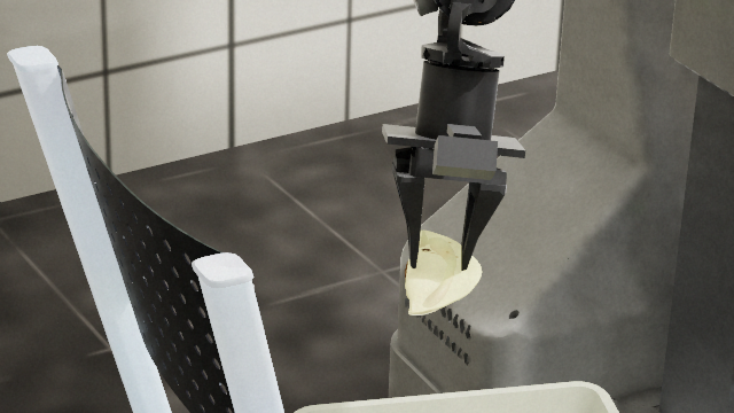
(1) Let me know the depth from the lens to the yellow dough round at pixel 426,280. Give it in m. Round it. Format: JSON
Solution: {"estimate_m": 1.5}
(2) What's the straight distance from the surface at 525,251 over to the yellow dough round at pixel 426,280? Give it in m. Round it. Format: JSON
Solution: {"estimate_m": 0.5}
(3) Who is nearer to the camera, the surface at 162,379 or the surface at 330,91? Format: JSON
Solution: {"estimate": "surface at 162,379"}
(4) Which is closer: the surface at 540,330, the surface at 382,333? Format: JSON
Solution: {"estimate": "surface at 540,330"}
